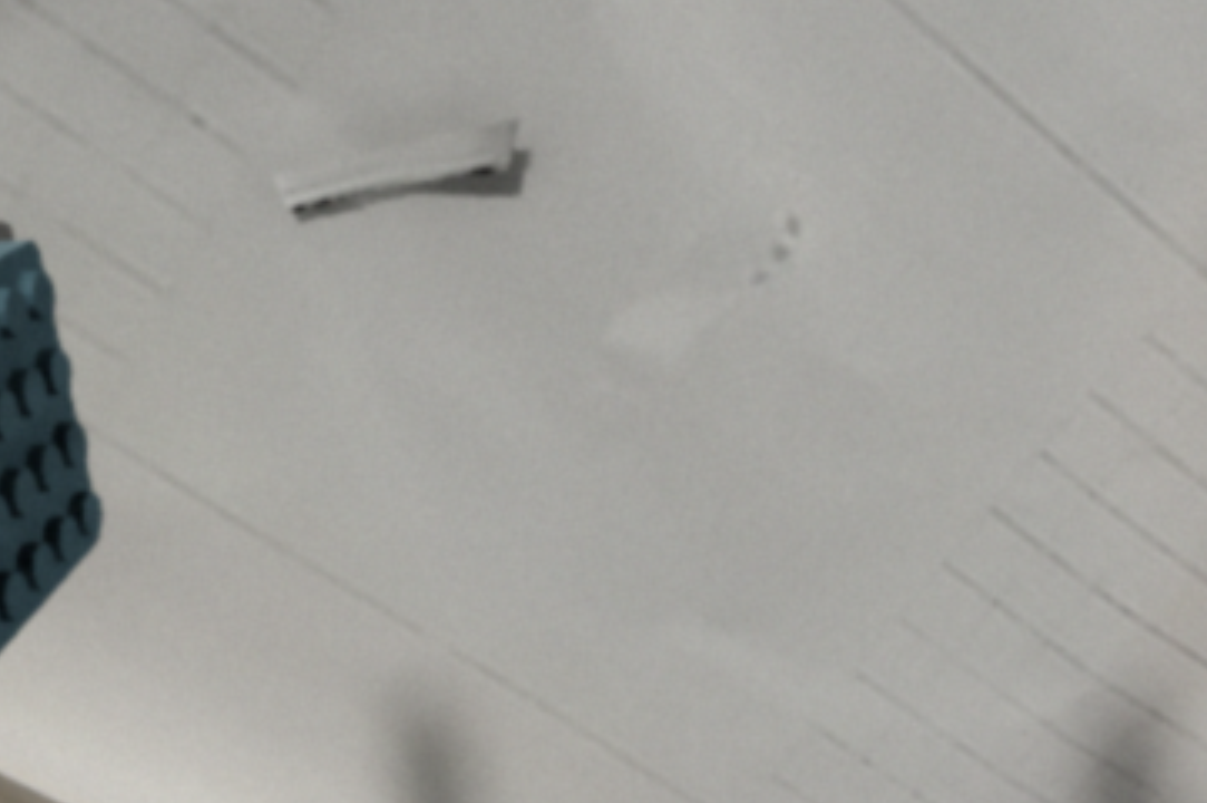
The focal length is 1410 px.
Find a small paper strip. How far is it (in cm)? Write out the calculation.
Position in the image: (416, 158)
Edge pixels: (281, 196), (514, 143)
Apparent size = sqrt((514 - 281)^2 + (196 - 143)^2) = 239 px
Real size ≈ 2.8 cm
Depth = focal length * real size / apparent size = 1410 * 2.8 / 239 = 16.5 cm
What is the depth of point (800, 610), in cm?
19.2
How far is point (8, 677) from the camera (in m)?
0.18
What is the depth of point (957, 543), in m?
0.19
